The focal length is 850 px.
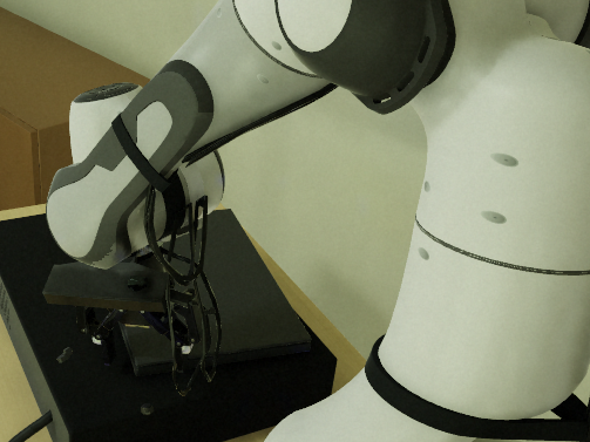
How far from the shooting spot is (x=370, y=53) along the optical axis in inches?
17.36

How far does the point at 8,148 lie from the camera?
207.1cm

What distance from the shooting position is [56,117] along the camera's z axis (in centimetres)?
204.7

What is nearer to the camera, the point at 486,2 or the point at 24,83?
the point at 486,2

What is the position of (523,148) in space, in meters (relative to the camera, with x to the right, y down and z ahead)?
(0.112, -0.036, 0.430)

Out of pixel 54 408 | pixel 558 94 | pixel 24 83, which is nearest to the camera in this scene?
pixel 558 94

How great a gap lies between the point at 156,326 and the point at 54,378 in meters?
0.16

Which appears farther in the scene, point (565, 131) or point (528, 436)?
point (528, 436)

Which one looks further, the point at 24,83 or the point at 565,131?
the point at 24,83

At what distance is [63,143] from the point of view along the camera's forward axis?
2.05 m

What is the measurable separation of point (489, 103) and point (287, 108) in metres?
0.22

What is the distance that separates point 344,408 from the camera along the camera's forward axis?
20.70 inches

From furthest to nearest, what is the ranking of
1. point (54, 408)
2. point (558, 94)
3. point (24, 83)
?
1. point (24, 83)
2. point (54, 408)
3. point (558, 94)

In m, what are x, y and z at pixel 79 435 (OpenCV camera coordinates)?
(-0.242, 0.241, 0.940)

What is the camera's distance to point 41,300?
3.706 ft

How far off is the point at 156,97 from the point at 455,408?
32.1 cm

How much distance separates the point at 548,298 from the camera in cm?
44.8

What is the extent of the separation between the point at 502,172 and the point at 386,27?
0.305 ft

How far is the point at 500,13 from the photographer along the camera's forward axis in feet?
1.51

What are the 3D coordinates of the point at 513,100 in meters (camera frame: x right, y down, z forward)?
(0.107, -0.060, 0.431)

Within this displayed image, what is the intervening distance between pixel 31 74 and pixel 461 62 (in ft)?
6.65

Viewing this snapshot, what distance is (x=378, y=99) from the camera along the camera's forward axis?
1.548ft

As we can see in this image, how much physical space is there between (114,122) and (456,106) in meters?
0.32
